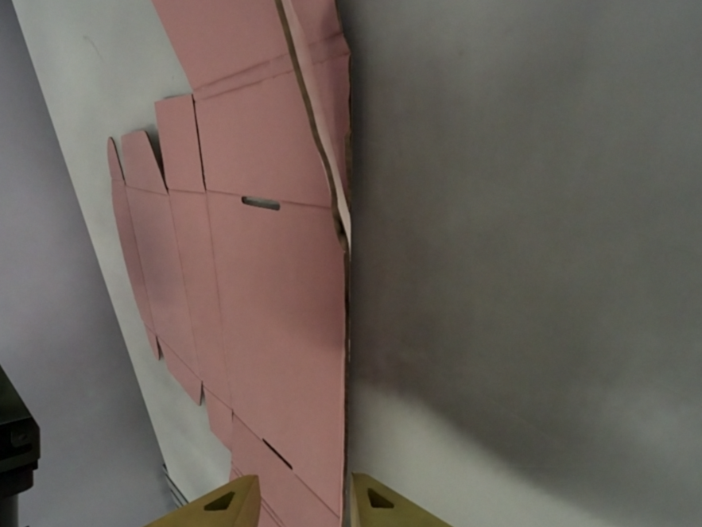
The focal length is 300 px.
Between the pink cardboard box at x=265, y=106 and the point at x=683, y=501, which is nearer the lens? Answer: The point at x=683, y=501.
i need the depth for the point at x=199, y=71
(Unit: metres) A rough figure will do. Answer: Around 0.12 metres.
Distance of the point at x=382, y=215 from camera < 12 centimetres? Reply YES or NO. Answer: YES.
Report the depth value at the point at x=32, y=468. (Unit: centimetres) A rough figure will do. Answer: Around 13 centimetres.
